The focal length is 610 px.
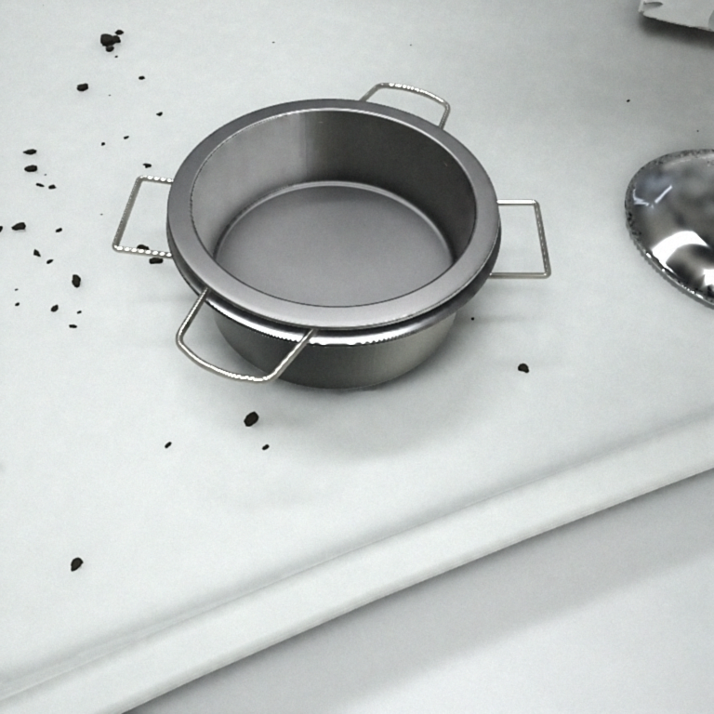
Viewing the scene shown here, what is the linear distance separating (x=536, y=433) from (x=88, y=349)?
0.15 m

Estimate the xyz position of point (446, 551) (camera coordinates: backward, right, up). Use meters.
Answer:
(-0.138, 0.020, -0.044)

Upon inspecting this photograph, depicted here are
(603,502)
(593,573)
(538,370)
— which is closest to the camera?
(603,502)

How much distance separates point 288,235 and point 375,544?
0.12 m

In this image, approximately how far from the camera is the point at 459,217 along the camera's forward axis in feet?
0.66

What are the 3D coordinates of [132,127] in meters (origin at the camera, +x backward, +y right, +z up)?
(-0.263, -0.097, 0.099)

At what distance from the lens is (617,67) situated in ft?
1.00

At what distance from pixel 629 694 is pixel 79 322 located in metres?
0.20

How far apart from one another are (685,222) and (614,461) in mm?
123

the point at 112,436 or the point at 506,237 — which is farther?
the point at 506,237

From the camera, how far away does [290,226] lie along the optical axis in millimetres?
216

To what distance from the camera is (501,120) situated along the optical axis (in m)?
0.28

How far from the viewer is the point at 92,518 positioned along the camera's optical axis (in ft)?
0.55

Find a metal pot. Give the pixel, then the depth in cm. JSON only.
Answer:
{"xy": [303, 193], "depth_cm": 22.6}

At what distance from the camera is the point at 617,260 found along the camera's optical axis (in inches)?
9.11

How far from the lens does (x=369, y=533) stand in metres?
0.17

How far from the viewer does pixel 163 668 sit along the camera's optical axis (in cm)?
12.3

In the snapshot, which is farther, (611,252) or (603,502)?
(611,252)
